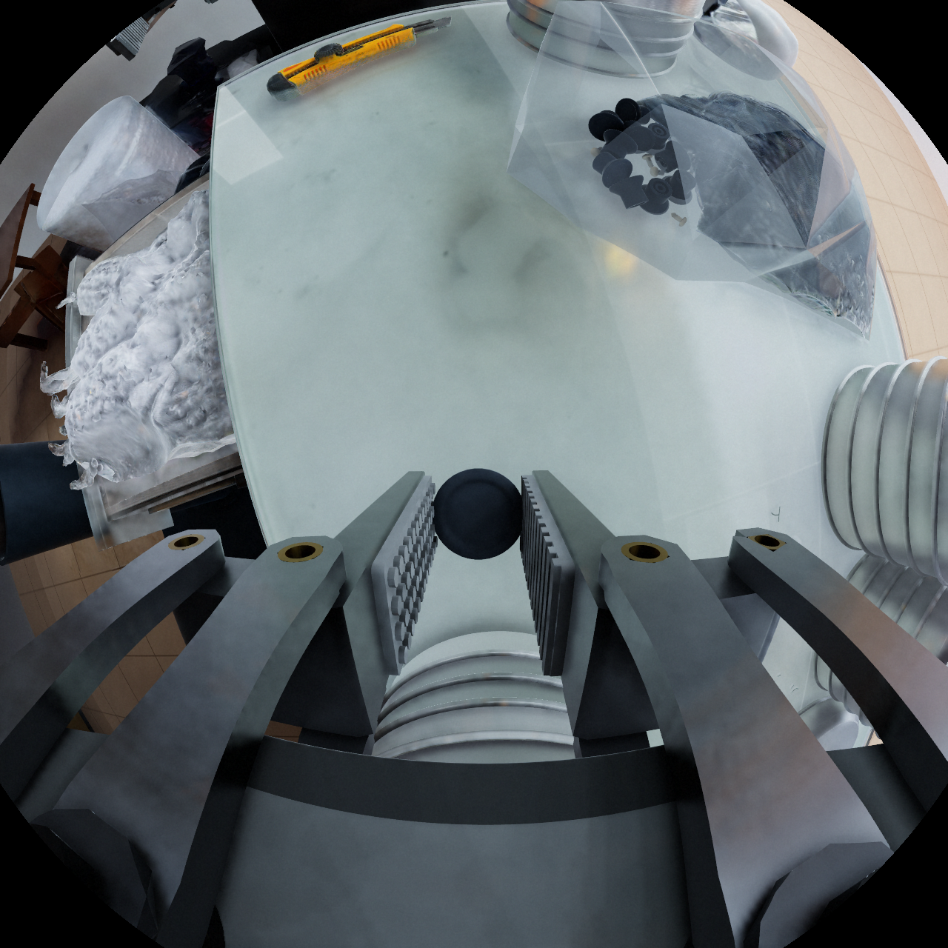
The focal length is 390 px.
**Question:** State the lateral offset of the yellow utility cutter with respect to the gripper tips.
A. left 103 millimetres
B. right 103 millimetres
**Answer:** A

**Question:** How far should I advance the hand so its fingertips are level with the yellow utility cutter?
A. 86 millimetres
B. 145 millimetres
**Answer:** B

